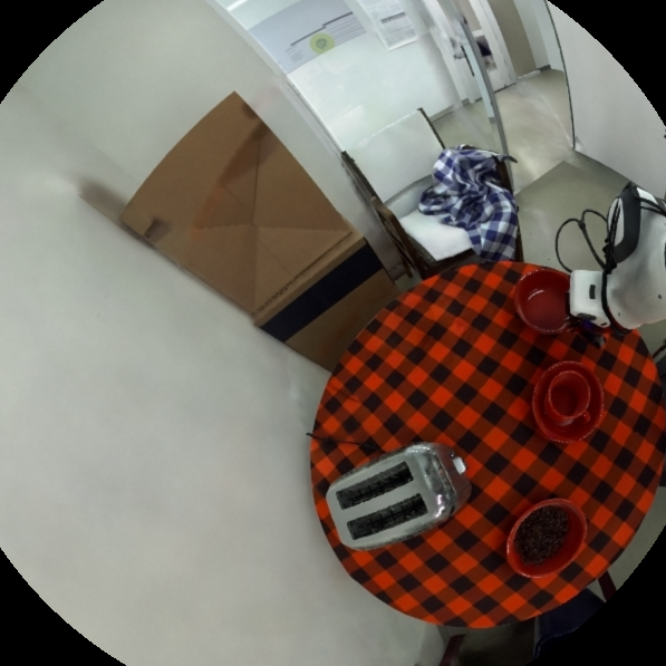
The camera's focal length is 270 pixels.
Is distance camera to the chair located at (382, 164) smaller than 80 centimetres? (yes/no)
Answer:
No.
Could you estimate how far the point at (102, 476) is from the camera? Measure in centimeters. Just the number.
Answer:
28.5
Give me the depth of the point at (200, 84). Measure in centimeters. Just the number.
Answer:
63.2
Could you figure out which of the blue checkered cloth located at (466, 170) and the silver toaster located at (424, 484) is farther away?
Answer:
blue checkered cloth
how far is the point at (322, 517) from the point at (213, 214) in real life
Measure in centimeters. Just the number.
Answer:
92.6
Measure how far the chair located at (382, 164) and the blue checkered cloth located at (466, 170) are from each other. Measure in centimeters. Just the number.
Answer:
38.6
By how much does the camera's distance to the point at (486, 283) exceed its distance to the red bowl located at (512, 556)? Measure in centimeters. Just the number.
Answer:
32.3
